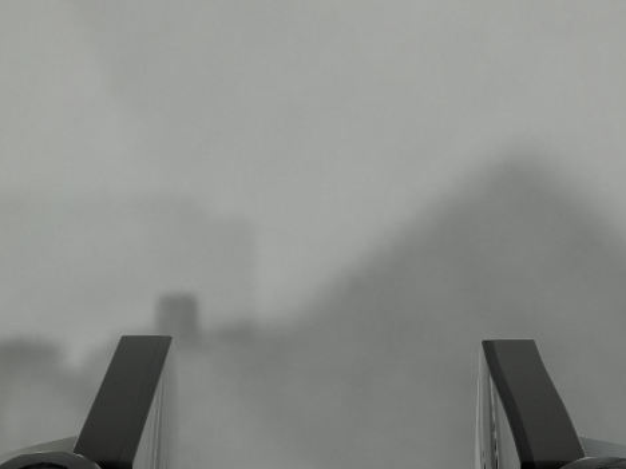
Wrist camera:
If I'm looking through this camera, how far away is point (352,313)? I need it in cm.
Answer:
21.5 centimetres.
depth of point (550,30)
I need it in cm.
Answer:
19.9 centimetres.
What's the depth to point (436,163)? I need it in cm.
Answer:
20.6 centimetres.
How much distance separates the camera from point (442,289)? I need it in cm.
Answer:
21.2 centimetres.
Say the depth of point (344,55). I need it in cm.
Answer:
20.2 centimetres.
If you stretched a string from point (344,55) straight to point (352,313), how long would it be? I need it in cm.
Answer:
4.5 centimetres.
